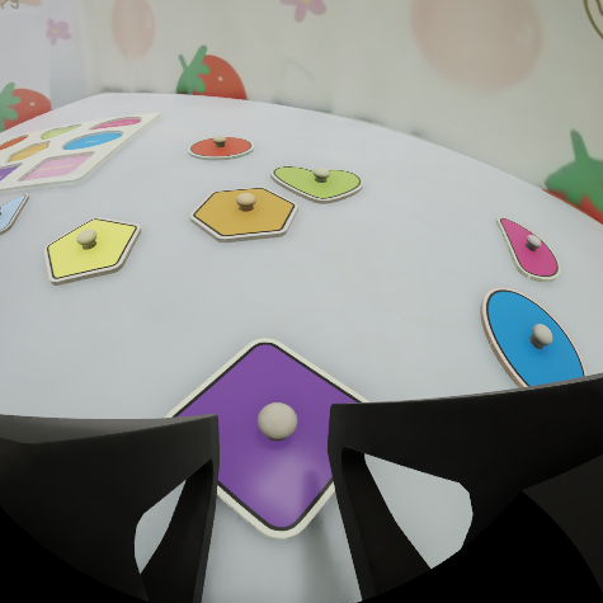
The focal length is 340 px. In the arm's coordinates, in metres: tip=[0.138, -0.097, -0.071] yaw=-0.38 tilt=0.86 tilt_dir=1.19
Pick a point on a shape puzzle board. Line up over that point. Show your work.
Shape puzzle board: at (47, 165)
Going straight down, the gripper lands at: (270, 462)
Error right in the picture: about -0.234 m
Error up in the picture: about 0.293 m
Picture right, in the arm's axes = (cos(yaw), sin(yaw)) = (cos(-0.38), sin(-0.38)) = (0.929, -0.371)
Picture up, in the arm's axes = (-sin(yaw), cos(yaw)) = (0.371, 0.929)
Move = error right * picture right + error up * picture up = -0.234 * (0.929, -0.371) + 0.293 * (0.371, 0.929) = (-0.109, 0.359) m
Target = tip + move = (0.138, -0.097) + (-0.109, 0.359) = (0.029, 0.262) m
Length of the move = sqrt((-0.109)^2 + 0.359^2) = 0.375 m
Lined up before the move (within 0.02 m)? 0.375 >= 0.02, so no
